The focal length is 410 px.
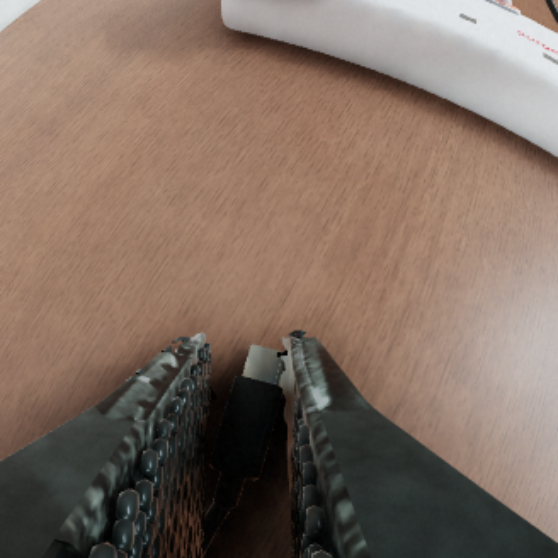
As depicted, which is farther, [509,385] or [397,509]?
[509,385]

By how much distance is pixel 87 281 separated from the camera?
102 millimetres

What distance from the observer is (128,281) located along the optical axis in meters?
0.102

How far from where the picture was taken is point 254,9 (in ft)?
0.441

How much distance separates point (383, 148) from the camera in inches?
4.79

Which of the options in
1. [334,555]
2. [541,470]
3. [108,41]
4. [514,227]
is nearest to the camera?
[334,555]

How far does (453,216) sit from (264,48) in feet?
0.316

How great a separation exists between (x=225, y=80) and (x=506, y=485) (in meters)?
0.152

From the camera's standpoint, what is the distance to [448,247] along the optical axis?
0.107 metres

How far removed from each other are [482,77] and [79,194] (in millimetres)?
136

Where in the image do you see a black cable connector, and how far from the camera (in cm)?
[262,371], 8.8 cm

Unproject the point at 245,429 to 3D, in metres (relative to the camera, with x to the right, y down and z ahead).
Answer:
(-0.007, 0.031, 0.081)

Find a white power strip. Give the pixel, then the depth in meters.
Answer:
(466, 63), 0.115 meters

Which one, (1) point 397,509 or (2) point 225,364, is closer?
(1) point 397,509

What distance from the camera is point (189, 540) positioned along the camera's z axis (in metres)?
0.055

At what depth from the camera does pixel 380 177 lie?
0.383 feet

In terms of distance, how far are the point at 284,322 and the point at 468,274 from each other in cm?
5.2

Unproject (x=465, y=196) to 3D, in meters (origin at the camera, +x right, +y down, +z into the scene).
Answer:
(0.057, -0.026, 0.115)

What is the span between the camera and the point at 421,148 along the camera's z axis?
122 millimetres
